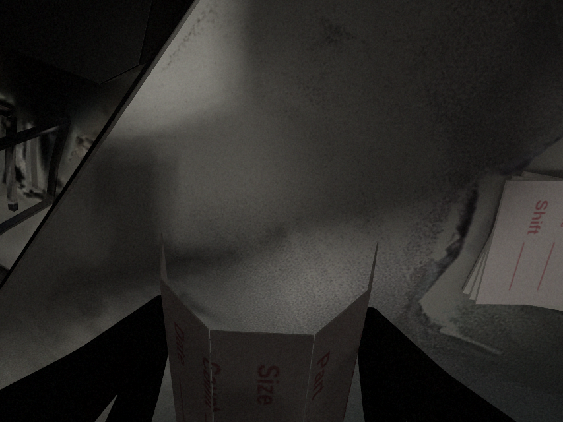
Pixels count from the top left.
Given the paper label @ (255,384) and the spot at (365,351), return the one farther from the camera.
Depth comparison of the paper label @ (255,384) and the spot at (365,351): the farther is the spot at (365,351).
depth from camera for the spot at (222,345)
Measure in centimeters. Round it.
The camera sees the spot at (222,345) at a depth of 7 centimeters.
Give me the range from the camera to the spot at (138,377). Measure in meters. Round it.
In camera coordinates, the spot at (138,377) has a depth of 0.09 meters.
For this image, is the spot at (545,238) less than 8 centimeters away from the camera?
no
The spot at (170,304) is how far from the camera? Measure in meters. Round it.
The spot at (170,304) is at a depth of 0.08 meters.
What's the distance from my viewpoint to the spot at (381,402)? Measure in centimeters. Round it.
From the viewpoint of this photo, the spot at (381,402) is 9 centimeters away.
